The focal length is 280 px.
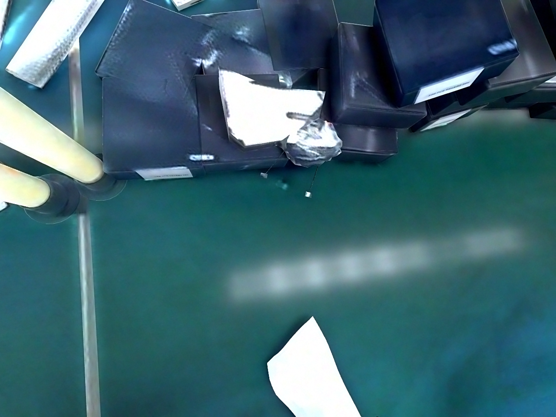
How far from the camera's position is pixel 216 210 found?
31.9cm

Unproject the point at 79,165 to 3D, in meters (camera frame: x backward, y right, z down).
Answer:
(-0.239, -0.172, -0.037)

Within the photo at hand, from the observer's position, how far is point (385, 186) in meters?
0.358

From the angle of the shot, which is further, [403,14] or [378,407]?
[378,407]

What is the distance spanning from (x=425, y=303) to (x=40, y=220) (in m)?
0.445

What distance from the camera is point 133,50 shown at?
296mm

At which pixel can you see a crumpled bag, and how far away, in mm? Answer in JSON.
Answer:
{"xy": [301, 150], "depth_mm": 288}

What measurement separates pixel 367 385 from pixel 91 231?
34.9 cm

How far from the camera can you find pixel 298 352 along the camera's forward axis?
0.941 feet

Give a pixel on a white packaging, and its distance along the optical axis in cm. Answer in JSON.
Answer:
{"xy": [291, 374], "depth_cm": 28.5}

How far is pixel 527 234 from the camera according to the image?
38.1 centimetres

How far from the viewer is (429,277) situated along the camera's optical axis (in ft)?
1.142

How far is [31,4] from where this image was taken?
32.3 cm

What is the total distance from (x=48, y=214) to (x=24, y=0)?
258 mm

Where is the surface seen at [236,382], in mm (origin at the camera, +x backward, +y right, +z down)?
(-294, -44, 185)

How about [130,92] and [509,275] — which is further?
[509,275]

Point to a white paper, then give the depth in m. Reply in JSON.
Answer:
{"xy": [247, 102], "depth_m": 0.274}

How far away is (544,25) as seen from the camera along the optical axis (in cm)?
31.3

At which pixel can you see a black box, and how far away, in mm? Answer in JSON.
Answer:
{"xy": [153, 138], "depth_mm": 284}

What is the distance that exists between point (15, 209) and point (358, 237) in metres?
0.377

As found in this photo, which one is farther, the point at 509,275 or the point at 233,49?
the point at 509,275
